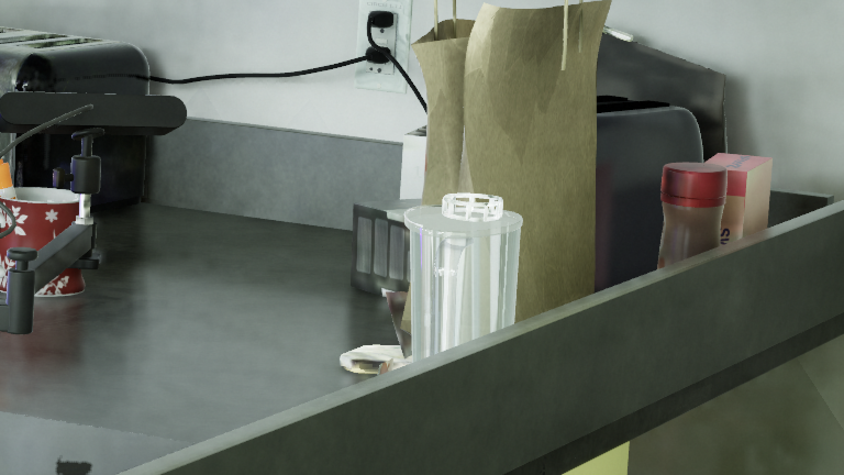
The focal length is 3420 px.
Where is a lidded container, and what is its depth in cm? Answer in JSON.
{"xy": [478, 221], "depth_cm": 276.1}
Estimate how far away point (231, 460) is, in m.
2.257
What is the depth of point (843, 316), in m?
3.555
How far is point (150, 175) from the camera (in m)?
3.909
